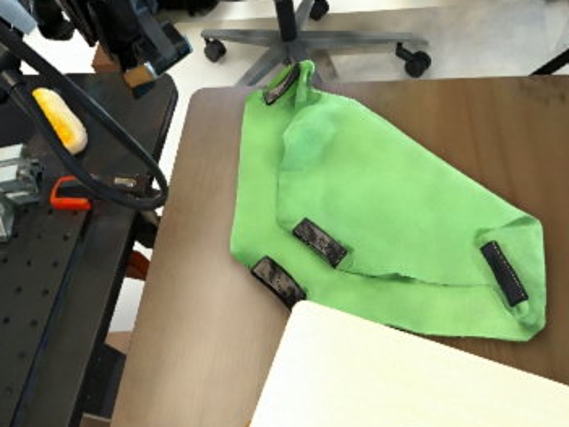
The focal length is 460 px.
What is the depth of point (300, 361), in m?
0.236
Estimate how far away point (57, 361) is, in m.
0.363
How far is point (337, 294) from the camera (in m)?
0.361
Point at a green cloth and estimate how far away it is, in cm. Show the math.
Pixel: (326, 232)
Endpoints: (241, 144), (522, 340)
Apparent size = √((522 − 241)² + (340 − 144)²) = 343 px
Physical size ≈ 28.2 cm
Distance from the camera = focal length × physical size ÷ apparent size = 460 × 28.2 ÷ 343 = 37.8 cm
